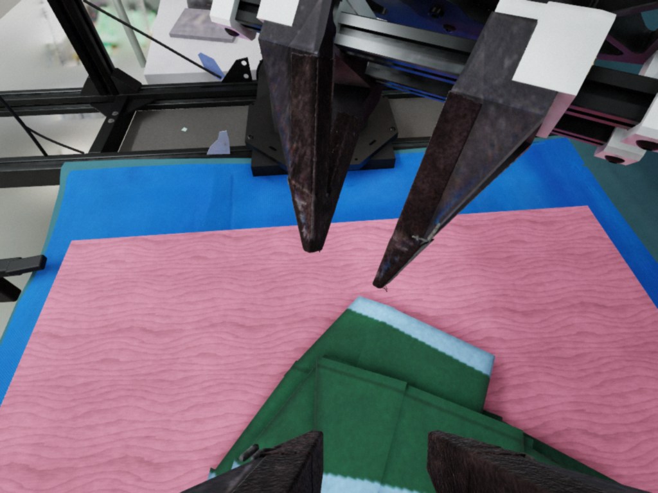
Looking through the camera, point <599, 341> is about 24.3 centimetres away.
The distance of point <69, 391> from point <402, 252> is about 23.2 centimetres.
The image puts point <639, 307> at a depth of 25.7 centimetres.
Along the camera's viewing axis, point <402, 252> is 12.6 centimetres out.
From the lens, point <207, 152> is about 49.5 centimetres away.
